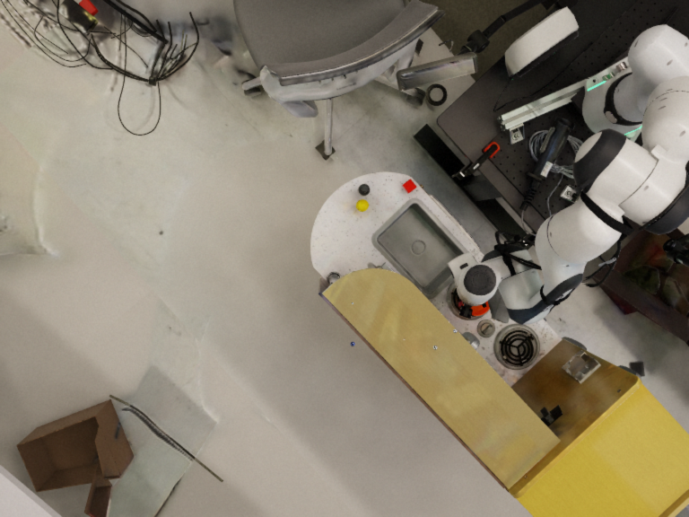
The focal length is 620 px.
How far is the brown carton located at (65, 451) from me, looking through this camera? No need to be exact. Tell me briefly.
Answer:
Around 2.4 m.
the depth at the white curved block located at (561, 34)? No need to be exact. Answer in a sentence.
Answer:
Its depth is about 1.5 m.
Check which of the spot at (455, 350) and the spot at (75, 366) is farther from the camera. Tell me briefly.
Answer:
The spot at (75, 366), I'd say.
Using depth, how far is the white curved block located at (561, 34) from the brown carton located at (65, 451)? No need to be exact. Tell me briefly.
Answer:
Straight line: 2.2 m.
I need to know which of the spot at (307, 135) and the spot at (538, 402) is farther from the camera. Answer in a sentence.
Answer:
The spot at (307, 135) is further away.
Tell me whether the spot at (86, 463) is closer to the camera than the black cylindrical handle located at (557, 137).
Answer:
No
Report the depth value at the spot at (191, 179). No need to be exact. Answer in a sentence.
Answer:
I'd say 2.3 m.
